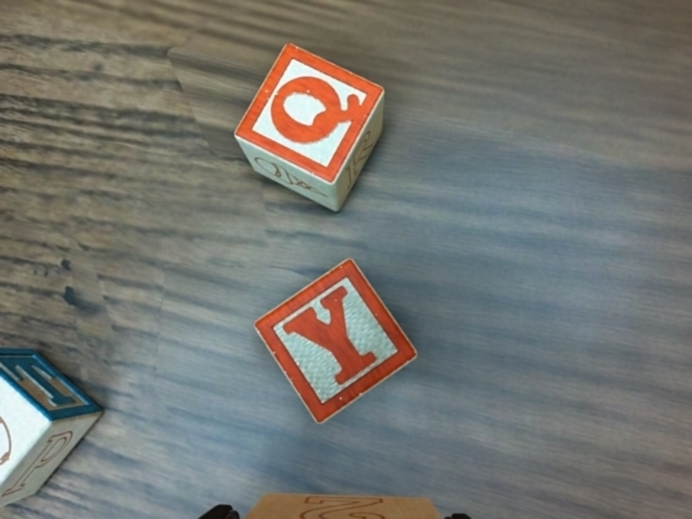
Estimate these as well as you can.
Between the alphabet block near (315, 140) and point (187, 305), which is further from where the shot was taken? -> point (187, 305)
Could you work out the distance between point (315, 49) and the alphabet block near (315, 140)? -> approximately 5.3cm
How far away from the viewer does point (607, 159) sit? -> approximately 18.3cm
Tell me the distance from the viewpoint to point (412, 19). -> approximately 19.3cm
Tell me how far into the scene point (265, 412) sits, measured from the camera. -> approximately 17.4cm
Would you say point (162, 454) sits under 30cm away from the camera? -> yes
